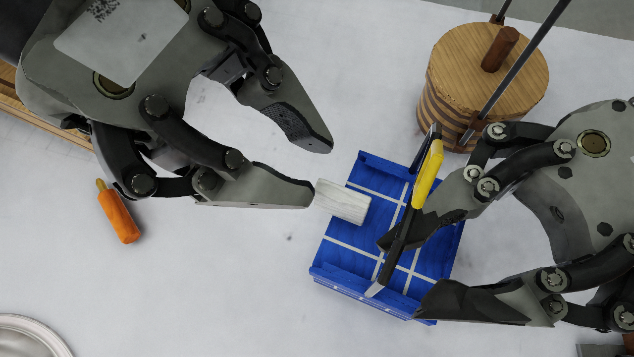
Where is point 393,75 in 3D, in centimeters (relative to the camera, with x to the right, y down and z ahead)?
(6.7, -9.1, 33.7)

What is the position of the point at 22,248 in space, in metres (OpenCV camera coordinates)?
(-0.219, 0.052, 0.282)

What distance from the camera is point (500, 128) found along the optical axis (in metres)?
0.176

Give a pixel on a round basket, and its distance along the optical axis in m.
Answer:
[473,85], 0.255 m

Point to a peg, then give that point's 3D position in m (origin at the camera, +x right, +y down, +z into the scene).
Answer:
[129,231], at (-0.134, 0.038, 0.272)

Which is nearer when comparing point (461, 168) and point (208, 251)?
point (461, 168)

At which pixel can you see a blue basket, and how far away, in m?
[388,298], 0.199 m

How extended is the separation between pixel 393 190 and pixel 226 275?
0.442 feet

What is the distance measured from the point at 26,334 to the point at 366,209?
9.68 inches

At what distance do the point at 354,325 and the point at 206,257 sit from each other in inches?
4.54

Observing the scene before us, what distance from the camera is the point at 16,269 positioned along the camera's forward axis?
276mm

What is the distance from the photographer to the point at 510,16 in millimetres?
1203

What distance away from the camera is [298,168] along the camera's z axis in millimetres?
304

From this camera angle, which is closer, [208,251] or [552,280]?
[552,280]

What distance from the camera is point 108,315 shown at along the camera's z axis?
263 mm

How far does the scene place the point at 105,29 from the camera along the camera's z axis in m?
0.130

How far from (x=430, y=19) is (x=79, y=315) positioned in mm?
379

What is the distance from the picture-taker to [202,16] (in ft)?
0.473

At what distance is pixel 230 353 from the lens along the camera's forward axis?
0.830ft

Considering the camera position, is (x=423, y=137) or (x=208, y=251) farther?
(x=423, y=137)
